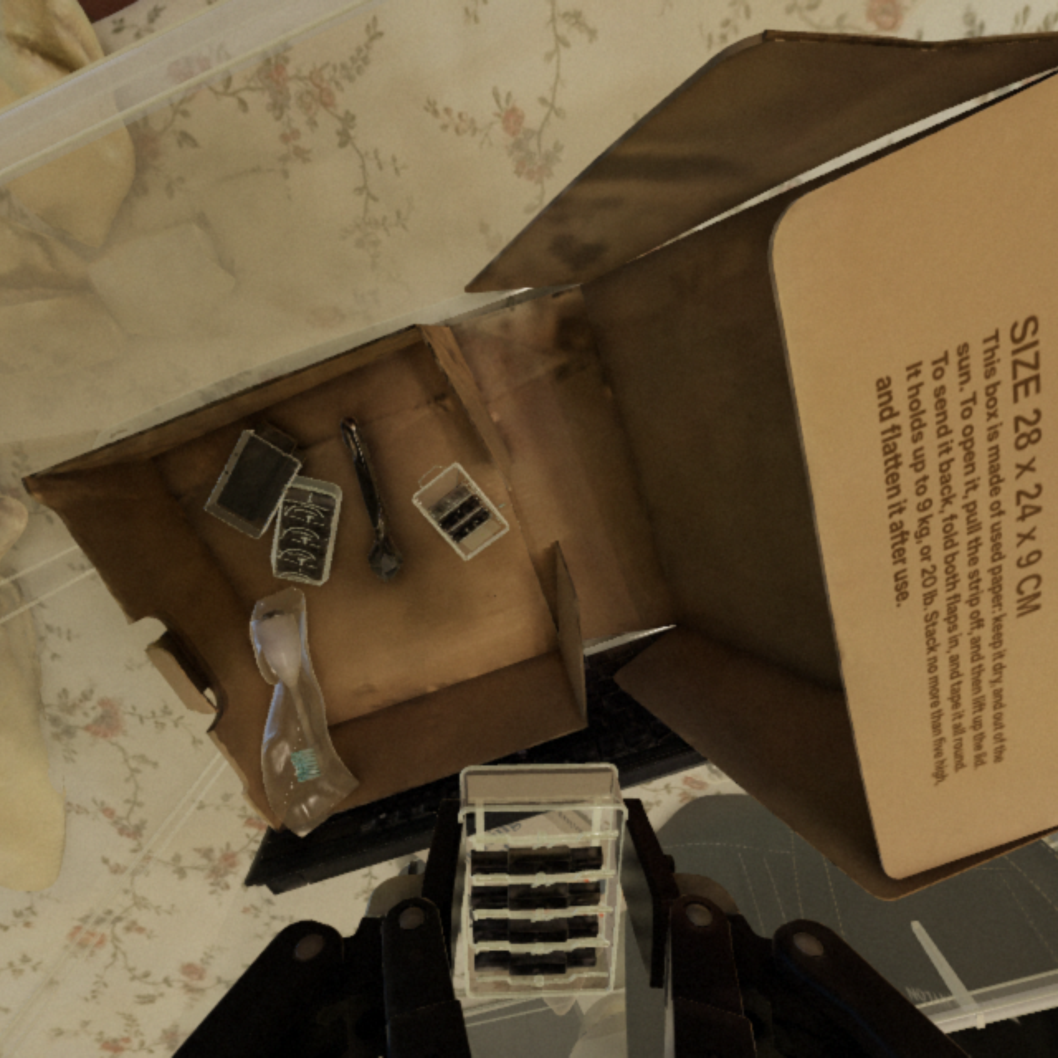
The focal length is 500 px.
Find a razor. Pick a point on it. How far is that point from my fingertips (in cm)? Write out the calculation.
Where the fingertips would meet: pixel (539, 826), depth ≈ 14.8 cm
Razor: pixel (384, 569), depth ≈ 39.2 cm
Forward = object depth - fingertip depth = 39.2 - 14.8 = 24.4 cm
Right of the fingertips ≈ -10.6 cm
Down from the fingertips ≈ -5.6 cm
Distance = √(forward² + right² + down²) = √(24.4² + (-10.6)² + (-5.6)²) = 27.2 cm
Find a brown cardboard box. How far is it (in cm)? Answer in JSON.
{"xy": [928, 366], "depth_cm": 12.9}
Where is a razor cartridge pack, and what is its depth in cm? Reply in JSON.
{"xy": [538, 910], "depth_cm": 14.6}
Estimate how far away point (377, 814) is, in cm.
35.5
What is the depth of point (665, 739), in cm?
33.1
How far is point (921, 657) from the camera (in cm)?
16.4
